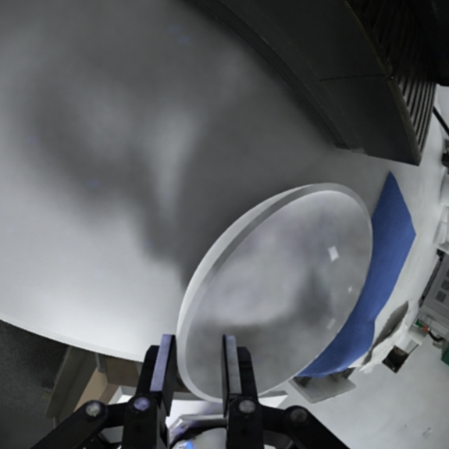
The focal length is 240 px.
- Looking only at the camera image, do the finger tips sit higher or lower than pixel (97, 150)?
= lower
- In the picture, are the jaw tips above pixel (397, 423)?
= yes
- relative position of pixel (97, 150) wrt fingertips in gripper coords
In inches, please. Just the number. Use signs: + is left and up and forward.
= [1.9, 3.9, 0.8]
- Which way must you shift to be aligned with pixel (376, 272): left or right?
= right
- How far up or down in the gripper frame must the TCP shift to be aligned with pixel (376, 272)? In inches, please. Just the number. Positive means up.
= -2.2
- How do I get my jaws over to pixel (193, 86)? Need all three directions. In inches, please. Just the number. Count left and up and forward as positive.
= [0.1, 5.1, 1.6]
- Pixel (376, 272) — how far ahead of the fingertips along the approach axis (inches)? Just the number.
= 6.8
